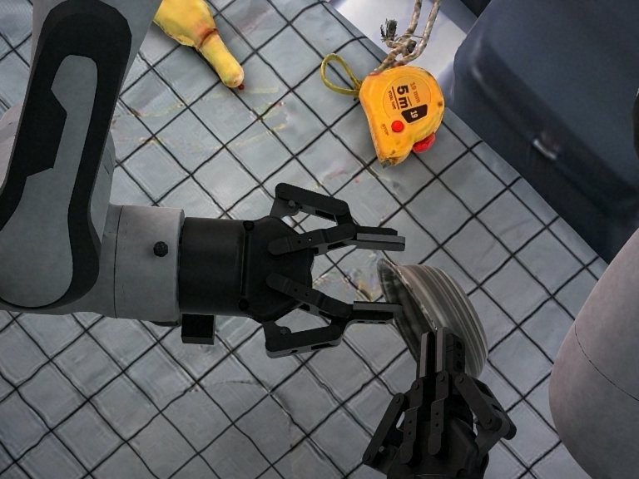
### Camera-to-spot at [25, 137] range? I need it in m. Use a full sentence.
The picture puts the spot at [25, 137] at a depth of 1.7 m.

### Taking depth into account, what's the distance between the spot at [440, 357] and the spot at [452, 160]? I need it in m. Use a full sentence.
The straight-line distance between the spot at [440, 357] and the spot at [452, 160] is 0.3 m.

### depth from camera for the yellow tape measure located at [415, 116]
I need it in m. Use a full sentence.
The yellow tape measure located at [415, 116] is at a depth of 2.0 m.

